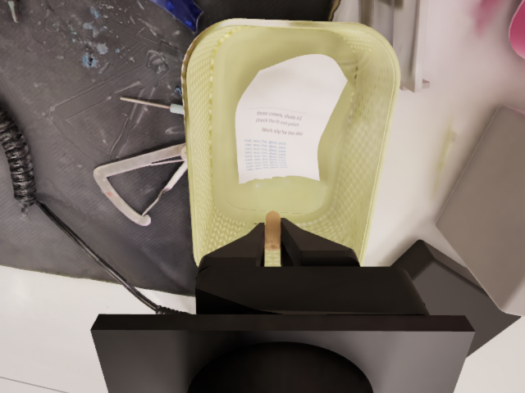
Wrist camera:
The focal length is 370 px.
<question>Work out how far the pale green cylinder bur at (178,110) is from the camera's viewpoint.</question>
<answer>It's 11.1 inches away.</answer>
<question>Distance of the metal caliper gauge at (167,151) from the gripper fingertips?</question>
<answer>5.4 inches away.</answer>
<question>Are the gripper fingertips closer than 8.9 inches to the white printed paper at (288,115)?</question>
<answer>Yes</answer>
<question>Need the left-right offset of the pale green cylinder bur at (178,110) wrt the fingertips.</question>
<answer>It's 2.7 inches to the left.</answer>
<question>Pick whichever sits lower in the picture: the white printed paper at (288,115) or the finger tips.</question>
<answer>In the picture, the finger tips appear lower than the white printed paper at (288,115).</answer>
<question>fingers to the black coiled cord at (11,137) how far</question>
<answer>About 8.7 inches.</answer>
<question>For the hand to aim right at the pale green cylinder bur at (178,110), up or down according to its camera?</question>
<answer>Up in the wrist-cam view.</answer>
